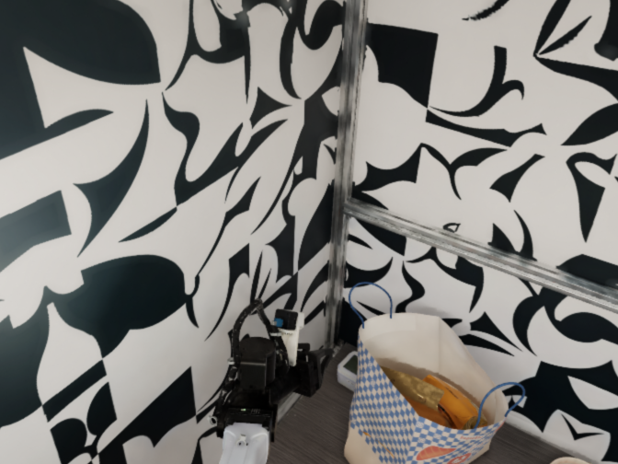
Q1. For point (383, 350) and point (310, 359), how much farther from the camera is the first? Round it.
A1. Approximately 23 cm

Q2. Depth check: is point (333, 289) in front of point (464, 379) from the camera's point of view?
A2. No

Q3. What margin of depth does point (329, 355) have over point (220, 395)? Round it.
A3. Approximately 17 cm

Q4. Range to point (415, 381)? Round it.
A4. Approximately 111 cm

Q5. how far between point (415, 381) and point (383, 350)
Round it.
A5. Approximately 13 cm

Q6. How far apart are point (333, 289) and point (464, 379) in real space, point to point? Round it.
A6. Approximately 38 cm

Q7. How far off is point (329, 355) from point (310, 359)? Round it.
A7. Approximately 6 cm

